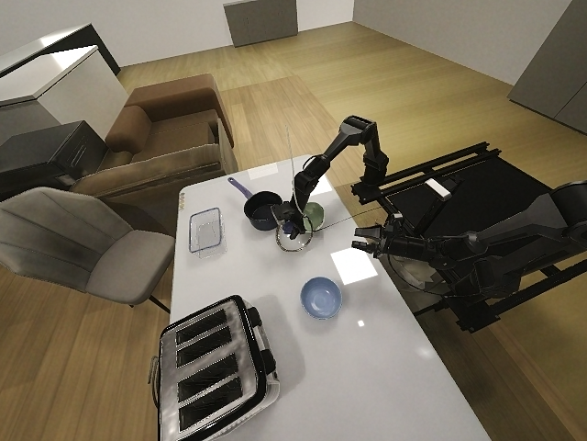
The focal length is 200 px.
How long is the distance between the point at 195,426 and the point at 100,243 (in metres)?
1.31

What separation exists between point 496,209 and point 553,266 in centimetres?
27.7

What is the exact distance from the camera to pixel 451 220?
899 millimetres

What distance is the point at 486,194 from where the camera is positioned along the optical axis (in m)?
0.96

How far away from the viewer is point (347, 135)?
63.5 cm

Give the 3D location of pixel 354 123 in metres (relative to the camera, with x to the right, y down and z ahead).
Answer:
(0.194, -0.308, 0.652)

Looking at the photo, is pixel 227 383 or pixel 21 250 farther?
pixel 21 250

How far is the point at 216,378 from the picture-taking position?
22.21 inches

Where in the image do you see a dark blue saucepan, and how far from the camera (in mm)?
[253, 204], 930 mm

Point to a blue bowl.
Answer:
(315, 299)

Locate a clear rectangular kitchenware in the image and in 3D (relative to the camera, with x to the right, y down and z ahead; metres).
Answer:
(199, 231), at (-0.380, 0.046, 0.826)

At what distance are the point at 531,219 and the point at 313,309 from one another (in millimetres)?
563

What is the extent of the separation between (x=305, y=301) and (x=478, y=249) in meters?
0.48

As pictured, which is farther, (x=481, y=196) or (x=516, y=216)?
(x=481, y=196)

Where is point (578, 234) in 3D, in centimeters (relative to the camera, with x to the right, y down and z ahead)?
(47.0, 2.3, 33.7)

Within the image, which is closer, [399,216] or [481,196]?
[399,216]

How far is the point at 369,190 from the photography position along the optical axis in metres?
1.00

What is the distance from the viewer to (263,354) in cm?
51.3

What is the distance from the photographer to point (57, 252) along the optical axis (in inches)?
41.79

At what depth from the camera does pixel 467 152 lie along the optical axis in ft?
3.67

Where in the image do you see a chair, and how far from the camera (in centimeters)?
(54, 239), 106.8 centimeters
